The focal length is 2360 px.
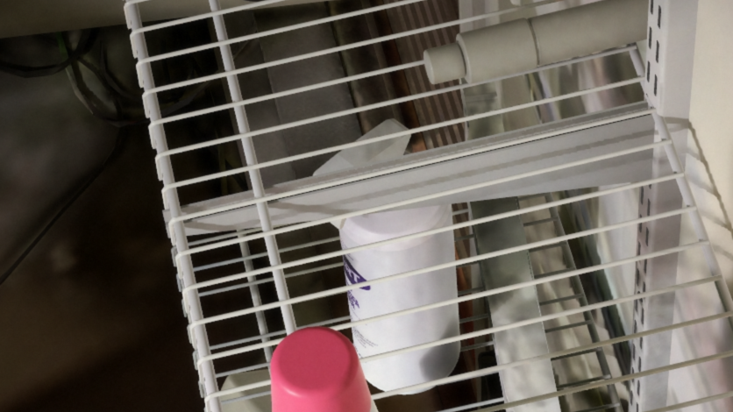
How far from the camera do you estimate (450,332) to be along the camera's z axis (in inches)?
68.25

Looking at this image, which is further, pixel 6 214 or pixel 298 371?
pixel 6 214

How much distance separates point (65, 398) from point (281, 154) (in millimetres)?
478

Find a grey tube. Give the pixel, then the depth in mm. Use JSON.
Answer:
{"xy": [577, 35], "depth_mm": 1432}

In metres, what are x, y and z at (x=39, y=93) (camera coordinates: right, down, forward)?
(-0.489, -0.169, 3.533)

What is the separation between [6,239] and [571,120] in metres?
2.047

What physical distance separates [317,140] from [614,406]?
1.519 metres

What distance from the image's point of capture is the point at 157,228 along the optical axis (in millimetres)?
3375

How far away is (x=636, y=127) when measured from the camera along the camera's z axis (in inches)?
56.68

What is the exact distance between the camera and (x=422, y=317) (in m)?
1.691

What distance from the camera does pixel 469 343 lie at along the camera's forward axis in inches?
118.42

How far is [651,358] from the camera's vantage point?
165.4 cm

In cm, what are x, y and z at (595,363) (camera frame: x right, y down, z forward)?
(19.2, 13.2, 198.4)

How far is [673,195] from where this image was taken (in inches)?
58.99

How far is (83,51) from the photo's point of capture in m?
3.575

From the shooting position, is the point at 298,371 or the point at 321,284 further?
the point at 321,284

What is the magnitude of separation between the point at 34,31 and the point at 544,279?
209.7 centimetres

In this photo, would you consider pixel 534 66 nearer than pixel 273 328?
Yes
